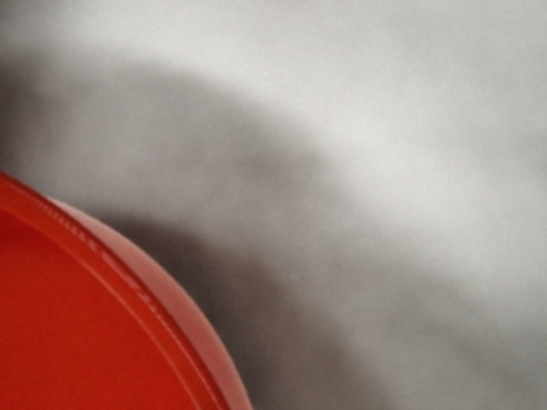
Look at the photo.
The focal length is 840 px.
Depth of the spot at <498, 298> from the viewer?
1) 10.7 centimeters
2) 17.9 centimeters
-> 2
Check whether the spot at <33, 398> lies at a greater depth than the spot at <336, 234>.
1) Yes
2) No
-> 1
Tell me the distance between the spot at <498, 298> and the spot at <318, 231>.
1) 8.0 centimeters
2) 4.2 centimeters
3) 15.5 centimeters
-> 2
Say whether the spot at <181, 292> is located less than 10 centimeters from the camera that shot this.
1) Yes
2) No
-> 2
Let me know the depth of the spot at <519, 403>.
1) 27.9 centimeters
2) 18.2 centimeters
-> 2
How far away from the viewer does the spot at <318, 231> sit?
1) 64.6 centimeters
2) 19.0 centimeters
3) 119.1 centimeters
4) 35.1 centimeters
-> 2
